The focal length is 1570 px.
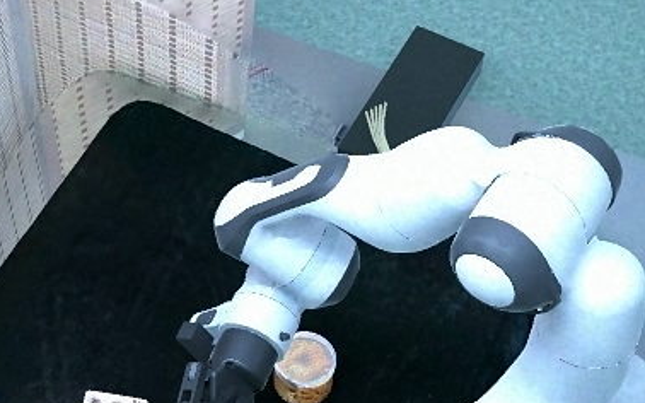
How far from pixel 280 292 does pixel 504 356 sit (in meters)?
0.502

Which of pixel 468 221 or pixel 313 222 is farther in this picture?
pixel 313 222

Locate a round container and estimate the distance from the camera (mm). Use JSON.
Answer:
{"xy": [284, 388], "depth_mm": 2159}

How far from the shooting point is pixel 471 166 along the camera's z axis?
1569 mm

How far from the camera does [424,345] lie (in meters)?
2.247

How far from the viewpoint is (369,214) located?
1.656 meters

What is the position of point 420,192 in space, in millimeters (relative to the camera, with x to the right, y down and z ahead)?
(99, -9, 1583)

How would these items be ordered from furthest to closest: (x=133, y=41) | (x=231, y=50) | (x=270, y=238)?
1. (x=231, y=50)
2. (x=133, y=41)
3. (x=270, y=238)

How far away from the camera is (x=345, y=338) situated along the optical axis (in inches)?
88.46

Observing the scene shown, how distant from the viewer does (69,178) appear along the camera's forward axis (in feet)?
7.800

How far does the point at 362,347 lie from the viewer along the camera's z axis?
2.240 meters

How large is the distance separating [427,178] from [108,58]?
55.42 inches

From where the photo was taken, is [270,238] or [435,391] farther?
[435,391]

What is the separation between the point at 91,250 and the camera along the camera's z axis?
7.591 ft

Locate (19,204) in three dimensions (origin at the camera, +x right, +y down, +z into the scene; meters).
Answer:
(-0.548, 0.005, 2.842)

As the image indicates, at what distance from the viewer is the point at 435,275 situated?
2.320 meters

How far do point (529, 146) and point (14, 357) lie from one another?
0.934m

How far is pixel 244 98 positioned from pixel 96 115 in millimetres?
413
